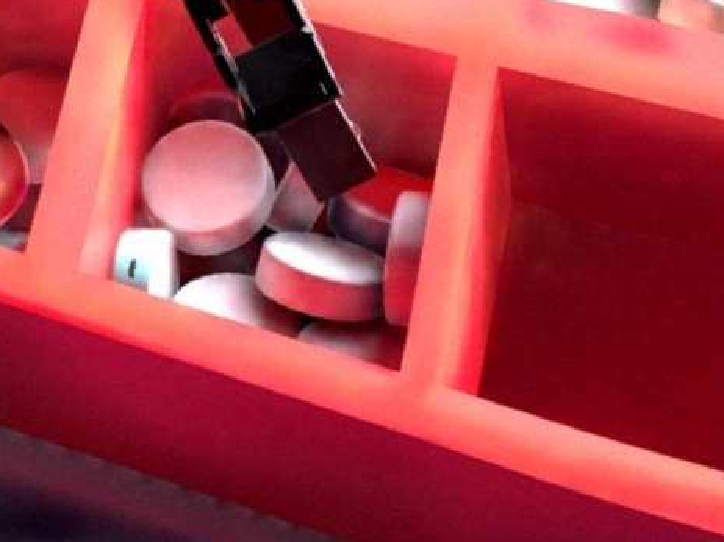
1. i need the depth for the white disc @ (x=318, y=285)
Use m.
roughly 1.72 m
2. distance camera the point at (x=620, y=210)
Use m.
roughly 1.77 m
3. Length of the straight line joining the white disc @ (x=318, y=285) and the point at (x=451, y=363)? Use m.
roughly 0.07 m
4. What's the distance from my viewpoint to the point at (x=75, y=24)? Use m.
roughly 1.80 m
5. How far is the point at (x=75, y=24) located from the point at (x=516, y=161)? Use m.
roughly 0.18 m
